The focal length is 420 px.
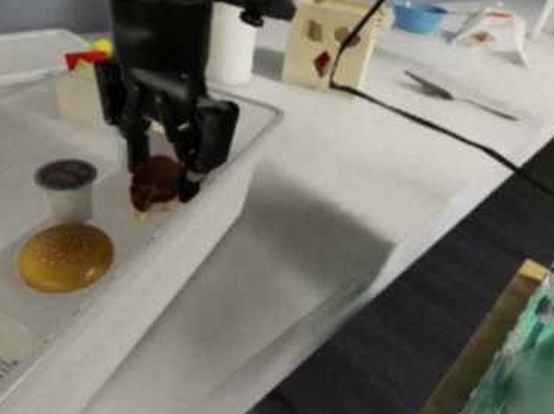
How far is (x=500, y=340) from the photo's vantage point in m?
0.516

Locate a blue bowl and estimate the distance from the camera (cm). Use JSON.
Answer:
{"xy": [424, 26], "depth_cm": 125.1}

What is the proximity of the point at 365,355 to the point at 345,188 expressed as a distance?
1.251 metres

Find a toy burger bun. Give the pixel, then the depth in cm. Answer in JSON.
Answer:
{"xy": [70, 257], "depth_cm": 31.7}

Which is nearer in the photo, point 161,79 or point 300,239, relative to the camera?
point 161,79

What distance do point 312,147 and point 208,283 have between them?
288 millimetres

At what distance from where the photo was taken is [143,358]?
286 mm

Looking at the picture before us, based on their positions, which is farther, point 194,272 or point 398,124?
point 398,124

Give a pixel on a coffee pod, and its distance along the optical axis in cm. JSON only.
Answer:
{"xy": [65, 183], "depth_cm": 34.3}

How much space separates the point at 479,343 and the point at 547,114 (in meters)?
0.559

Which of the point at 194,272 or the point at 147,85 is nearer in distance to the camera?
the point at 147,85

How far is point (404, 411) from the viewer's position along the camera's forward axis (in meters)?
1.436

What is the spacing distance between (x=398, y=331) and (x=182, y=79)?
161.3cm

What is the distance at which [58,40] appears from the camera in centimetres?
73.8

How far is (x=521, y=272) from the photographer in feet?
2.054

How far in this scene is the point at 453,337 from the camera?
1.721m

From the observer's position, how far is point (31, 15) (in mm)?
739

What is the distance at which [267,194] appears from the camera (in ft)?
1.529

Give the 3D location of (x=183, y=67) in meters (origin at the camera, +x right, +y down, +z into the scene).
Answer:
(-0.068, -0.102, 0.295)

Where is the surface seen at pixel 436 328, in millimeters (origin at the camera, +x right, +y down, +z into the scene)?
(649, 494, 1745)

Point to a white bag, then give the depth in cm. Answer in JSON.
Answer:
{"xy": [500, 26], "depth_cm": 115.1}
